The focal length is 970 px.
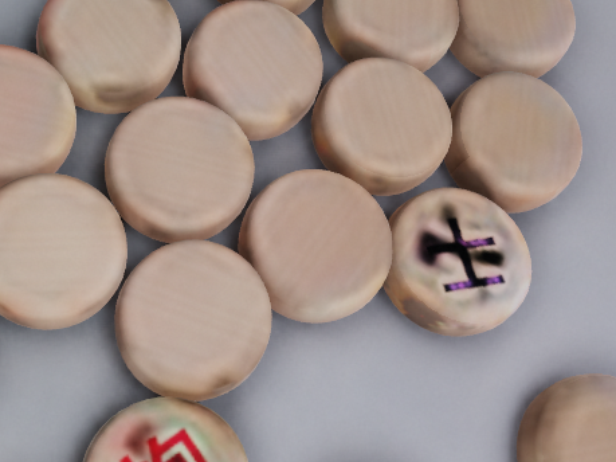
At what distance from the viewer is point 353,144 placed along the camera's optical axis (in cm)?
17.8

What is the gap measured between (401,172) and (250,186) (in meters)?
0.029

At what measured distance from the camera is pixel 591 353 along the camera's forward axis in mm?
189

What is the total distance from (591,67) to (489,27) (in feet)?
0.099

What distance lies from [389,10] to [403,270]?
0.053 metres

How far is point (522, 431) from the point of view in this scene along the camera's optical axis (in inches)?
6.91

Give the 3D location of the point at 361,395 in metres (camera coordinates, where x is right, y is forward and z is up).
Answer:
(0.009, 0.174, -0.029)

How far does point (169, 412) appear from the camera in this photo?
0.504 feet

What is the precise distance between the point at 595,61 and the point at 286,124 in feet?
0.248

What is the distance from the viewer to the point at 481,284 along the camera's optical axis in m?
0.176

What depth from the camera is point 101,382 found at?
16.2 centimetres

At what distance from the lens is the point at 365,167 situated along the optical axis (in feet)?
0.584

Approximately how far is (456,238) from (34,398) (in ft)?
0.259

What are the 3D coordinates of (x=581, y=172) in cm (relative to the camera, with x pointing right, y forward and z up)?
(5.6, 20.2, 1.2)

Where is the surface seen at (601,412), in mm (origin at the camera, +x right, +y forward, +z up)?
(50, 174, -31)

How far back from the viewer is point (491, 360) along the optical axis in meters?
0.183

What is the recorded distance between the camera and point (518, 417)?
181 millimetres

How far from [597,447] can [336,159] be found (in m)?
0.067
